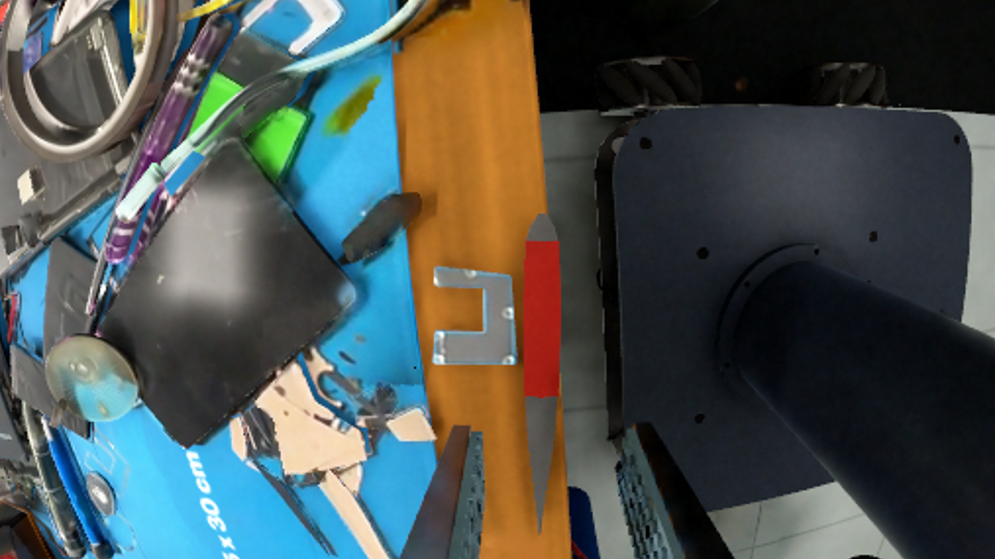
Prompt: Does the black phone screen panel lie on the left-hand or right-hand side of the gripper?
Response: Pretty sure it's left.

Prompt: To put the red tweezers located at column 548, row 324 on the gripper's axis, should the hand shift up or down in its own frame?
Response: For pointing at the red tweezers located at column 548, row 324, the required vertical shift in gripper coordinates is up.

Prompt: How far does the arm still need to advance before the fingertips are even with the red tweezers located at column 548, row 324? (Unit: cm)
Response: That'd be 3.2 centimetres.

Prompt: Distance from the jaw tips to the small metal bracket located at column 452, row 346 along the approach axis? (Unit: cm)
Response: The small metal bracket located at column 452, row 346: 3.6 centimetres.

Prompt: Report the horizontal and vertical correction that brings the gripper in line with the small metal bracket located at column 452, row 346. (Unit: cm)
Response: Correction is 3.0 centimetres left and 2.0 centimetres up.

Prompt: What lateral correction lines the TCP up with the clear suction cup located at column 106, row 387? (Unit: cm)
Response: Approximately 17.2 centimetres left.

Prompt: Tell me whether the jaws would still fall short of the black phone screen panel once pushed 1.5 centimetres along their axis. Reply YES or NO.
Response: YES

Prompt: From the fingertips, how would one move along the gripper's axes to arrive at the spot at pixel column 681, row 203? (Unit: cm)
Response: Move 14.8 centimetres right, 3.5 centimetres up and 36.5 centimetres forward.

